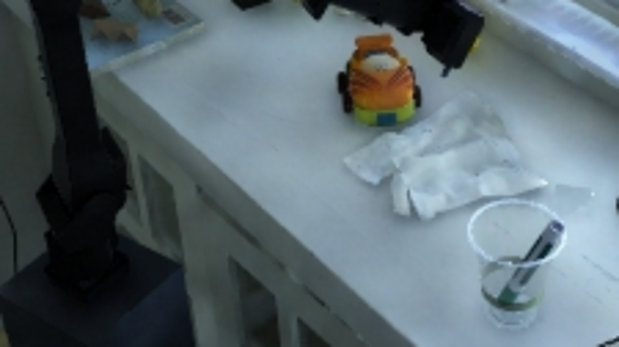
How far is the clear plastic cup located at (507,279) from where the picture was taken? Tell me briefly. Maybe 3.9 feet.
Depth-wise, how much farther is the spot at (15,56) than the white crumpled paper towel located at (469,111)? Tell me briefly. Close to 1.7 feet.
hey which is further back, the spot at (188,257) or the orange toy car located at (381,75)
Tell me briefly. The spot at (188,257) is the more distant one.
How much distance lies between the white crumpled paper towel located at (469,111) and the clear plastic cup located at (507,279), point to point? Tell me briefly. ~1.2 feet
